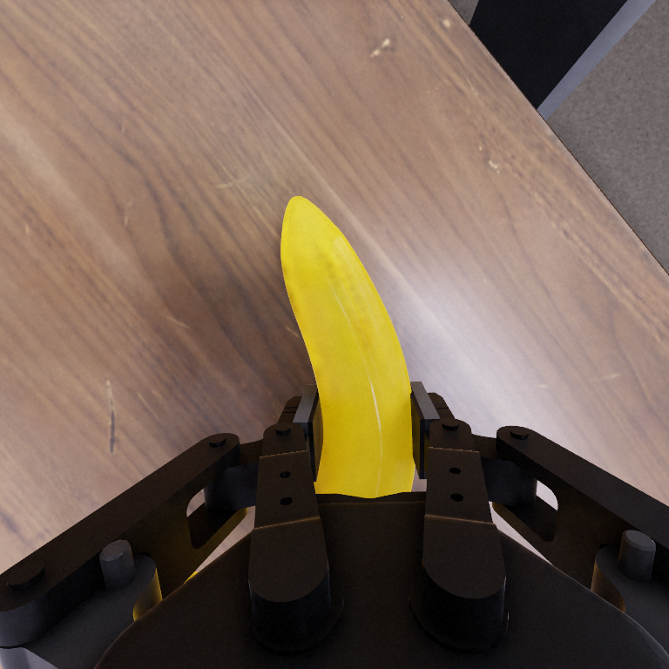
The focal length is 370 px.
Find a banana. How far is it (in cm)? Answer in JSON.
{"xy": [375, 427], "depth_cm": 12.8}
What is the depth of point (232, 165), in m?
0.193
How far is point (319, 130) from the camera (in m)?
0.193
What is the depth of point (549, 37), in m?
0.406
